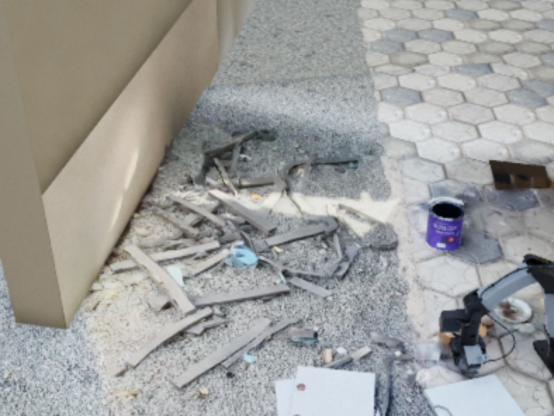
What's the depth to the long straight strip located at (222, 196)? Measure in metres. about 3.47 metres
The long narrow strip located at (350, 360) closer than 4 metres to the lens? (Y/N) Y
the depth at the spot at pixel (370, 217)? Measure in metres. about 3.36 metres
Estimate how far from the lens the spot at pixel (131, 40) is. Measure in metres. about 3.16 metres
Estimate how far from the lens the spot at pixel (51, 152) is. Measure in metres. about 2.50 metres
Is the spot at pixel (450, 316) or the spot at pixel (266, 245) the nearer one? the spot at pixel (450, 316)
